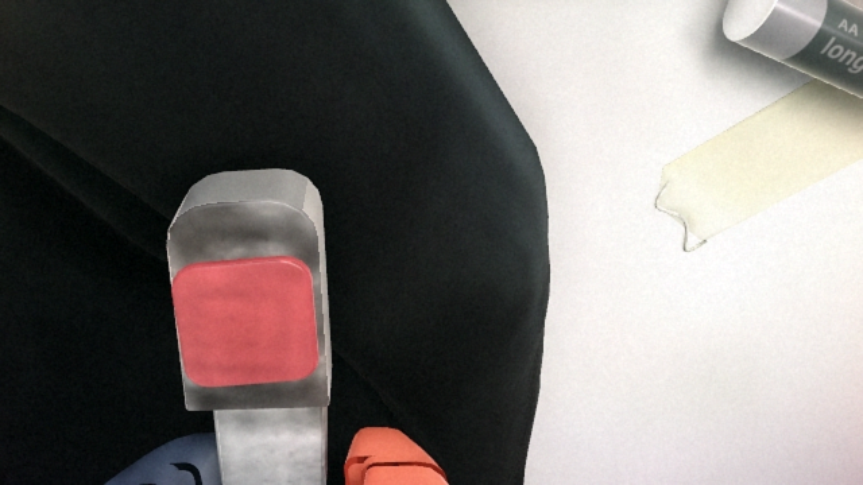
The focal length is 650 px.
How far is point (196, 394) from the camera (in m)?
0.065
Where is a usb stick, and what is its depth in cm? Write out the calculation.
Location: (231, 342)
Endpoints: (176, 333), (328, 324)
Size in the image = √((328 − 176)² + (333 − 324)²) = 152 px
Actual size ≈ 1.4 cm
Depth = focal length × actual size / size in the image = 650 × 1.4 / 152 = 6.0 cm
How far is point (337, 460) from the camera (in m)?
0.168
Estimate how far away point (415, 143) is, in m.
0.086
